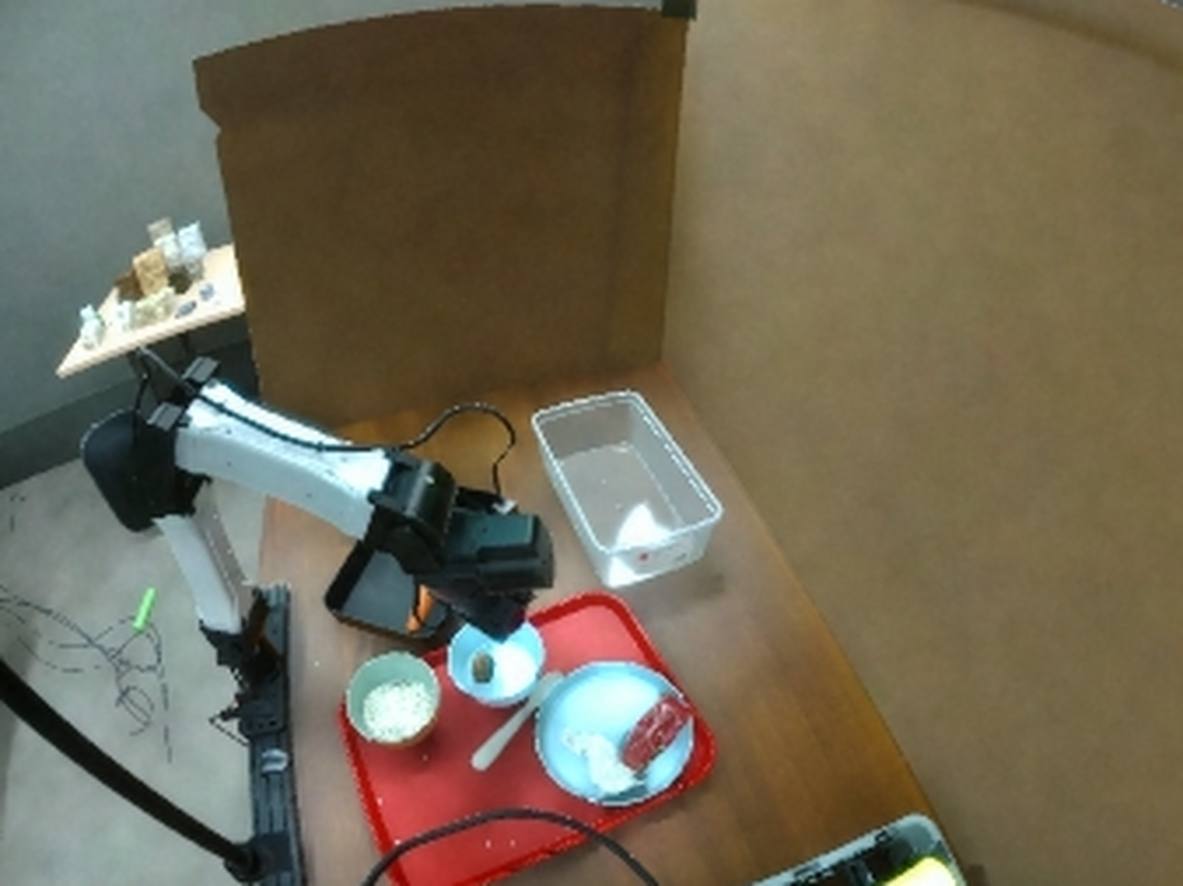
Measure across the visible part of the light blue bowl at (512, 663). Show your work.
Real size ≈ 11.8 cm
Edges: (448, 665), (541, 665)
Size in pixels = 541 - 448 = 93 px
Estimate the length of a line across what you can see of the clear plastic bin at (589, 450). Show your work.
Real size ≈ 19.1 cm
Edges: (567, 510), (681, 453)
Size in pixels = √((681 - 567)² + (510 - 453)²) = 127 px
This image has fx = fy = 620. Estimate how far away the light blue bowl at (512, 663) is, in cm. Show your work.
Depth = focal length · real size / size in pixels = 620 · 11.8 / 93 = 78.7 cm
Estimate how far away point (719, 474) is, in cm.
104.4
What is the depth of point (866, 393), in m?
0.660
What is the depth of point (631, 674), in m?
0.763
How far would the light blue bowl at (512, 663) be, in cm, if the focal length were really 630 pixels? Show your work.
Depth = focal length · real size / size in pixels = 630 · 11.8 / 93 = 79.9 cm
